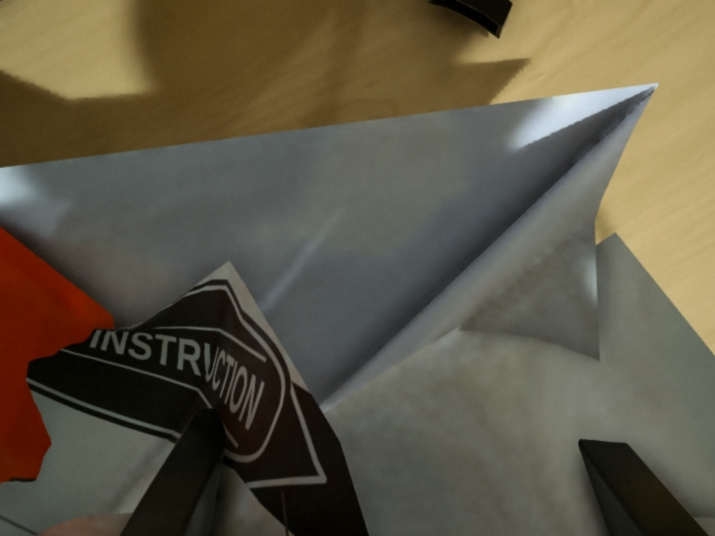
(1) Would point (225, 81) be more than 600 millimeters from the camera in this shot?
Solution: No
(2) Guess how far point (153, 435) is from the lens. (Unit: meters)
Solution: Looking through the camera, point (153, 435) is about 0.115 meters away.
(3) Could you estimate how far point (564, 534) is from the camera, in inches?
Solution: The range from the camera to point (564, 534) is 2.9 inches.
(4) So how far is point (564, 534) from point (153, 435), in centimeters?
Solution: A string stretched from point (564, 534) to point (153, 435) would measure 7.8 centimeters.
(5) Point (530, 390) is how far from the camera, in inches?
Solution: The z-distance from the camera to point (530, 390) is 3.7 inches.
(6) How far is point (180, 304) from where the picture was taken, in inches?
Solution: The distance from the camera to point (180, 304) is 4.3 inches.
